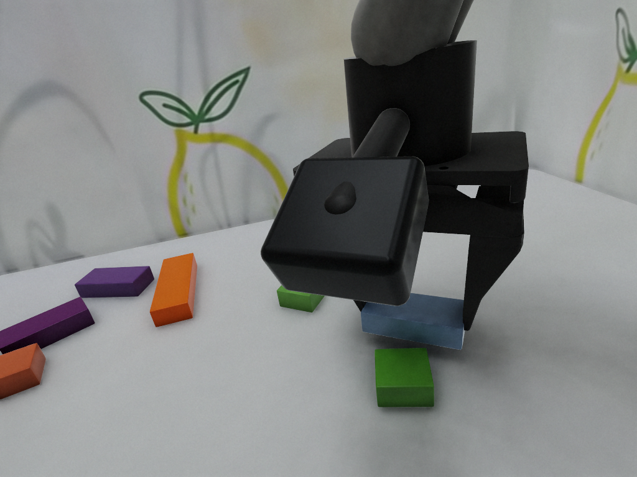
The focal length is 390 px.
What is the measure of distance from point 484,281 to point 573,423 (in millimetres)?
79

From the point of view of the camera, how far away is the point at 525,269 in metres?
0.294

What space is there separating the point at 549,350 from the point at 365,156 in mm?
175

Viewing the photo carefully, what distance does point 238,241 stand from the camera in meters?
0.411

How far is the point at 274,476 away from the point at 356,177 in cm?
14.4

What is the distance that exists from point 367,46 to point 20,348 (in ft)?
1.004

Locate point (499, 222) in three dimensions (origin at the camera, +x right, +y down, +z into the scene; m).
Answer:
(0.073, -0.007, 0.156)

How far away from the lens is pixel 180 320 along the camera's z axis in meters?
0.294

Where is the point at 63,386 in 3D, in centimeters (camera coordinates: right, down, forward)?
(-16.3, 9.5, 24.8)

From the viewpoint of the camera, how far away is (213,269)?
36.2 centimetres

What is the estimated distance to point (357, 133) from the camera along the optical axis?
17.5 cm

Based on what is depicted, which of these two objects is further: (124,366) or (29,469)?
(124,366)

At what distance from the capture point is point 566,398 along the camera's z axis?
192 millimetres

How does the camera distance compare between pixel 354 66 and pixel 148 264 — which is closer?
pixel 354 66

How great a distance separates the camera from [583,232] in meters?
0.332

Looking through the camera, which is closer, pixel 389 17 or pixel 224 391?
pixel 389 17

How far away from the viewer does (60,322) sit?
0.290 m
